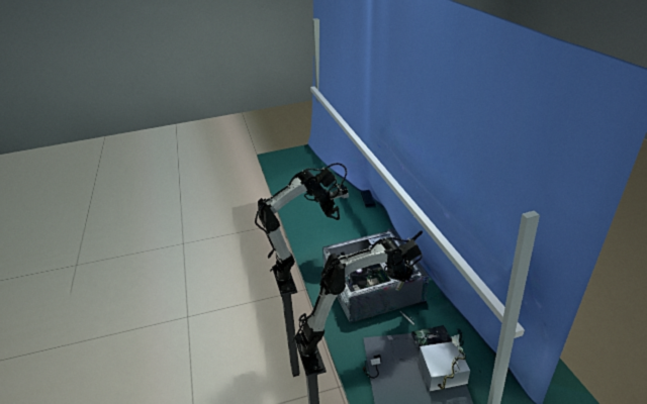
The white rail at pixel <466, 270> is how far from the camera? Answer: 1.66 meters.
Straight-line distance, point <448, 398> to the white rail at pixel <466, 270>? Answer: 0.50 meters.
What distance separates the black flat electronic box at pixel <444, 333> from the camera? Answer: 1.98 meters.
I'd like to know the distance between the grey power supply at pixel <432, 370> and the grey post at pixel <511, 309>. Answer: 0.52 meters.
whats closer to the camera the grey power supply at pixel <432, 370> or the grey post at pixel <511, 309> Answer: The grey post.
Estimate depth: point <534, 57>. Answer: 1.36 meters.
